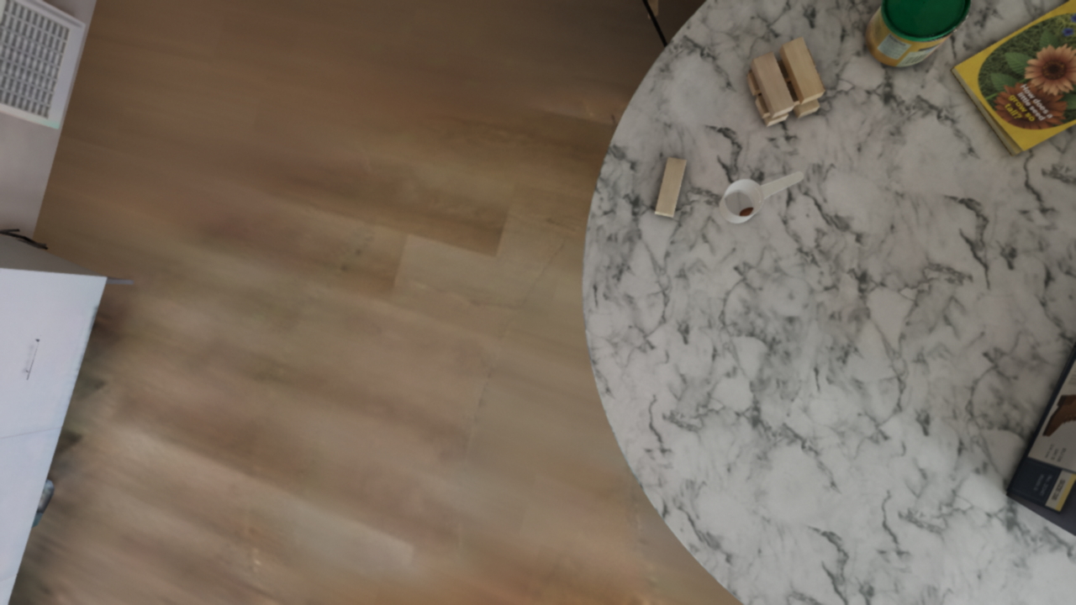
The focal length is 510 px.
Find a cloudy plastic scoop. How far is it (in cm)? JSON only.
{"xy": [732, 208], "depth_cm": 67.5}
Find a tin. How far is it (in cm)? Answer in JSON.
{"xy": [894, 48], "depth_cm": 60.9}
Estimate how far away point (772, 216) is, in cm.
66.4
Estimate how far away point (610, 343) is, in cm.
70.3
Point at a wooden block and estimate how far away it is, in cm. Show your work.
Pixel: (764, 77)
Edge pixels: (760, 56), (783, 113)
Apparent size = sqrt((783 - 760)**2 + (113 - 56)**2) = 61 px
Actual size ~ 7.7 cm
Distance = focal length * actual size / apparent size = 510 * 7.7 / 61 = 64.4 cm
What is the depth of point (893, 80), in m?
0.640
